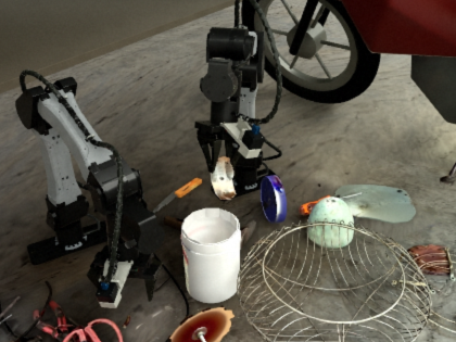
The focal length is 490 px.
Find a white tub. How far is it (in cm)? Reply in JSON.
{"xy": [222, 266], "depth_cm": 99.7}
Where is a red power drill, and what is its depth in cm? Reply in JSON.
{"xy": [194, 329], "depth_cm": 89.8}
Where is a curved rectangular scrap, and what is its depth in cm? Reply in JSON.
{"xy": [218, 180], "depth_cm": 98.5}
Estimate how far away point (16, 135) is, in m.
1.689
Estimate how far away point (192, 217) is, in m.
1.054
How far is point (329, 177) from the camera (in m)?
1.462
